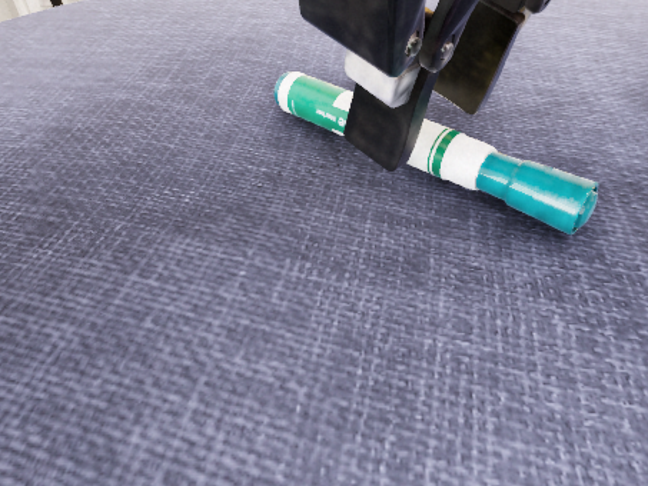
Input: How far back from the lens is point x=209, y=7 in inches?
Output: The depth is 13.0 in.
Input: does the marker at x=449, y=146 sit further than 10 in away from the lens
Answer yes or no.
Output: no
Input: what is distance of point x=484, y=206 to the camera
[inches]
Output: Somewhere near 6.7 in.
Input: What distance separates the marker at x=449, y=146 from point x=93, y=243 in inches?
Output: roughly 4.8 in
